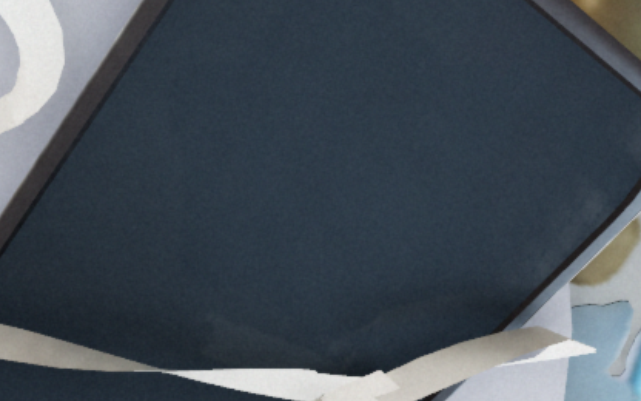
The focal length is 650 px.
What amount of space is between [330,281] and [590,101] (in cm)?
4.8

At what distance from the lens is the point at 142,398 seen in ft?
0.381

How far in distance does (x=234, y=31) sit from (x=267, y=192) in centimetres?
2.4

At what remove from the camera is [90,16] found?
0.322 feet

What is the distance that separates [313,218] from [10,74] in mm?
52

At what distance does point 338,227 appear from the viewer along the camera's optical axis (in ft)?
0.332

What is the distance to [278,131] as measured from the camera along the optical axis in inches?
3.72

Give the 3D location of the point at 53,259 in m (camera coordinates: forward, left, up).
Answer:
(0.105, 0.042, -0.009)

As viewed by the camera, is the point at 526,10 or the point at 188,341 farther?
the point at 188,341

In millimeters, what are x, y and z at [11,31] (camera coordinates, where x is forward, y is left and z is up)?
(100, 47, 26)

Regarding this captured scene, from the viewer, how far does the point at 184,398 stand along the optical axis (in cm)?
11.6

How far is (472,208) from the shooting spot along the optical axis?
0.326 feet

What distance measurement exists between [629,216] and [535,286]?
0.018 m

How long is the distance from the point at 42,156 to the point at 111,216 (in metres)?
0.013

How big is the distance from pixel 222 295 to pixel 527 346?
0.049 m

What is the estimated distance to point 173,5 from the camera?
87 mm

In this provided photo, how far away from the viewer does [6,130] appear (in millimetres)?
101

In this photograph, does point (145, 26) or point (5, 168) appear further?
point (5, 168)

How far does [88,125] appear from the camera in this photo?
95 millimetres

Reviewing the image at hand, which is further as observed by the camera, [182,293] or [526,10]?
[182,293]

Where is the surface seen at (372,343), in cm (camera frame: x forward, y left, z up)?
(11.0, -0.9, -2.4)
